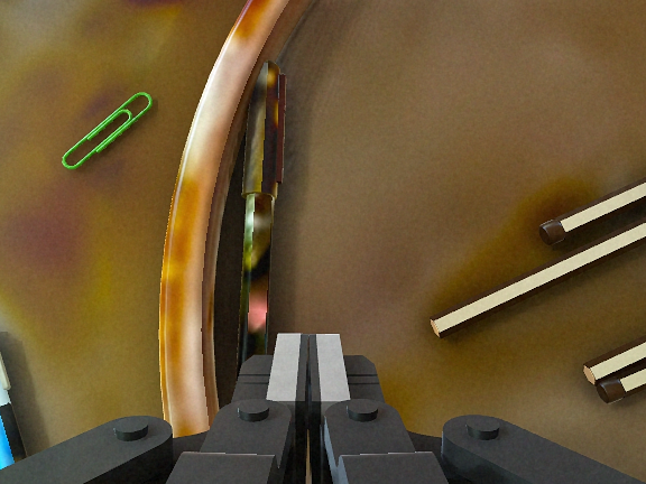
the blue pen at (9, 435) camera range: 23.1 centimetres
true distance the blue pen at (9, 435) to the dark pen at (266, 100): 13.8 centimetres
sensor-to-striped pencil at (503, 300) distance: 22.3 centimetres
